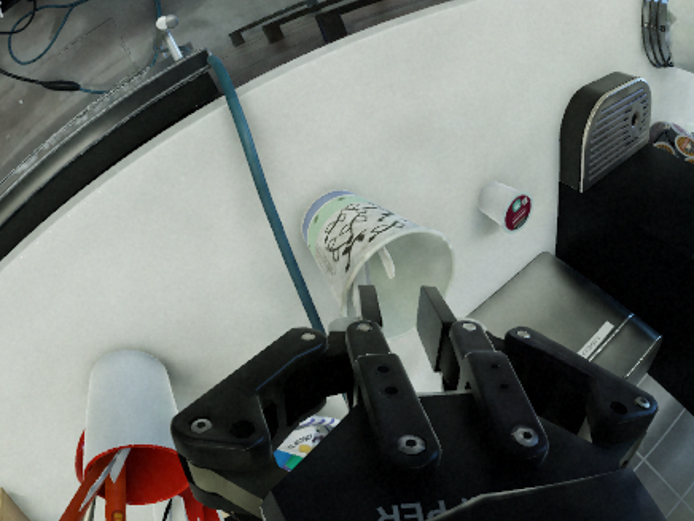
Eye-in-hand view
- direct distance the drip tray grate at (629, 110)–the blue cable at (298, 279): 48.0 centimeters.
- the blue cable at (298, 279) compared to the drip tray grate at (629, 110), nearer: The blue cable.
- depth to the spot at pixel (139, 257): 27.5 centimeters.
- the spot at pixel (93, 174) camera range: 27.4 centimeters.
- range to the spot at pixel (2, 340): 23.9 centimeters.
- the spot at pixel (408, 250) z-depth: 30.7 centimeters.
